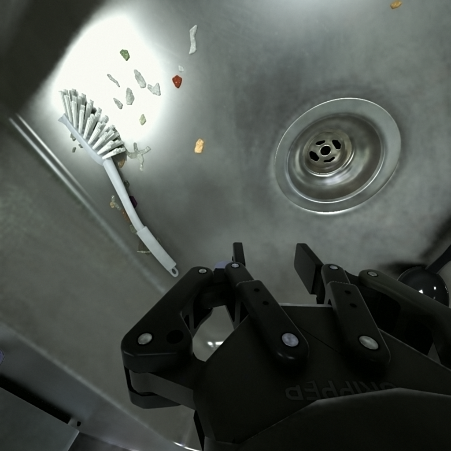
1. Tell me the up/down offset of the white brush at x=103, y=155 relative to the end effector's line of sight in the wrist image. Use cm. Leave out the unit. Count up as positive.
7.5
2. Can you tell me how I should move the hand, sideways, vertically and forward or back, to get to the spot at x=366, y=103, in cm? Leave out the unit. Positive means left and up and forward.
[-8.5, 11.6, 5.0]
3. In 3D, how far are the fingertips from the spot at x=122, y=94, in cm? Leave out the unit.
21.6
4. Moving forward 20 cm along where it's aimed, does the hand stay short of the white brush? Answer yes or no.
No
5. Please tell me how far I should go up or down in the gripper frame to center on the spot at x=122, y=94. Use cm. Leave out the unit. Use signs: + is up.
13.4
